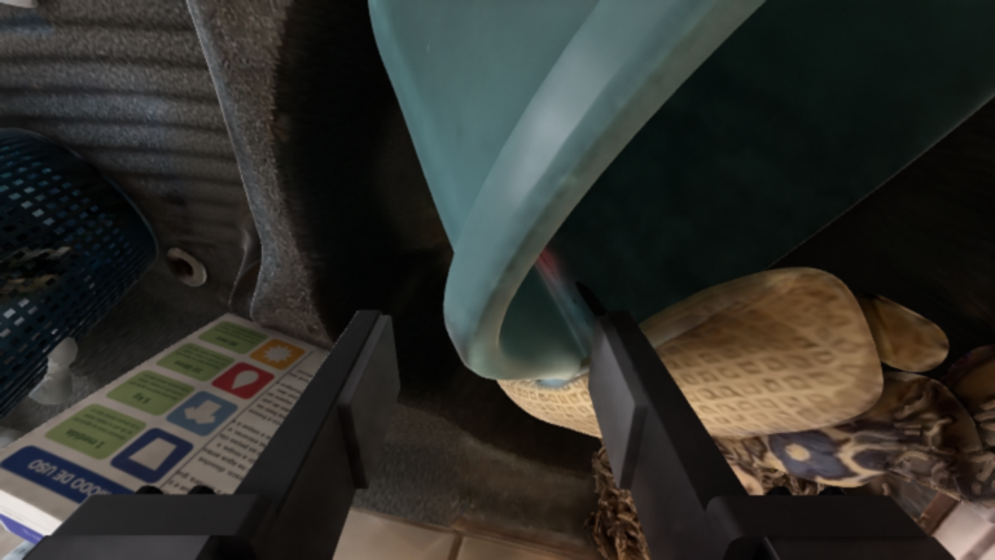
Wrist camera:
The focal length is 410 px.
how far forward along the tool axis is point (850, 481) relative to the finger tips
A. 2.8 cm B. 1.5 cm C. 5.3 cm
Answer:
C.
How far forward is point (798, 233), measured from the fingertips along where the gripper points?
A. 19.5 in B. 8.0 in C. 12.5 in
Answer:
B.
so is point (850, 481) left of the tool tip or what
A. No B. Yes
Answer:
A.
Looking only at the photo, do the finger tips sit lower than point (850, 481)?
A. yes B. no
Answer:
B.
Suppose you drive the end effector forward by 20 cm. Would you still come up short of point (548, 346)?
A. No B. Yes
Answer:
A.
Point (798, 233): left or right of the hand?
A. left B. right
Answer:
B.
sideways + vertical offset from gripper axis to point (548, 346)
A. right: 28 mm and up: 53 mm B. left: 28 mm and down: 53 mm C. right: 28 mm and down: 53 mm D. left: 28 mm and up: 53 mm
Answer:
C.
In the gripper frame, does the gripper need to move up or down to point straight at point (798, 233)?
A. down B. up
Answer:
A.
